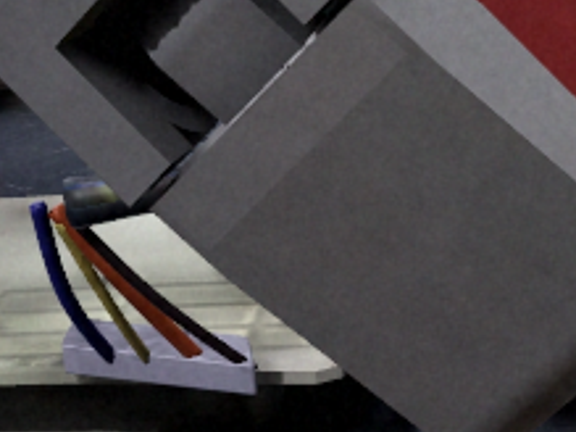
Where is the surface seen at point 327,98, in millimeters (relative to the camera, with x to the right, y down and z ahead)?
(4, -12, 175)

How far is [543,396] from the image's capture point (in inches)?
7.48

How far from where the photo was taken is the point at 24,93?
0.602 ft

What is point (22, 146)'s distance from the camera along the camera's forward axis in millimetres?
493

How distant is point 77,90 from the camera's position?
0.596 ft

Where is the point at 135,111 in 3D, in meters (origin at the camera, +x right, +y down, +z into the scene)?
(-0.016, -0.011, 0.183)

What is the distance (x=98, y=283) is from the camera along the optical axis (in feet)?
0.892

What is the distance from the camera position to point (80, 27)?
0.183 m

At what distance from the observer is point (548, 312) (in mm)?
184

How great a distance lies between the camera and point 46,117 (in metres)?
0.184

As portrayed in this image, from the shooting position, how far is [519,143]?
6.88 inches
